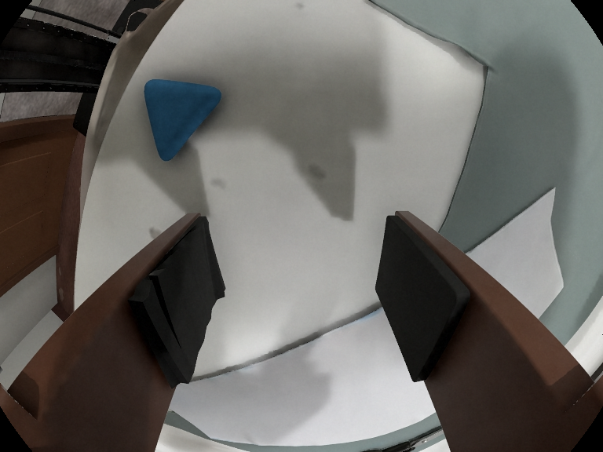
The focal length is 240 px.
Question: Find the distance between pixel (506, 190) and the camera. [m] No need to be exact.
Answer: Roughly 0.09 metres from the viewpoint.

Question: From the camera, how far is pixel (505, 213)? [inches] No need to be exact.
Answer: 4 inches.

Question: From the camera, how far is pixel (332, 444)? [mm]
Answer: Pixel (332, 444) sits about 185 millimetres away.

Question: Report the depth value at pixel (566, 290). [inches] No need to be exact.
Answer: Maybe 4 inches.

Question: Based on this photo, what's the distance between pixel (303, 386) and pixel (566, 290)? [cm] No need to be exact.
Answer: ~24 centimetres

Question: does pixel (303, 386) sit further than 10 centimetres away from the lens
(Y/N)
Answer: Y

